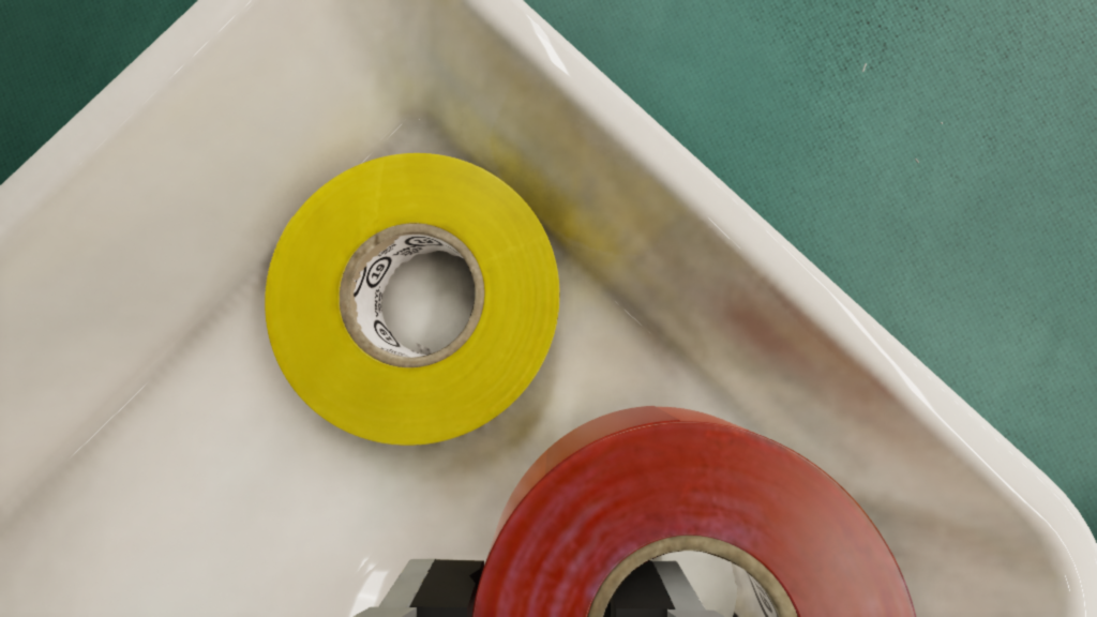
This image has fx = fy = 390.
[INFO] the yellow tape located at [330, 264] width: 75 mm
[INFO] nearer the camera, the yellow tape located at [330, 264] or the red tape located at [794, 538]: The red tape
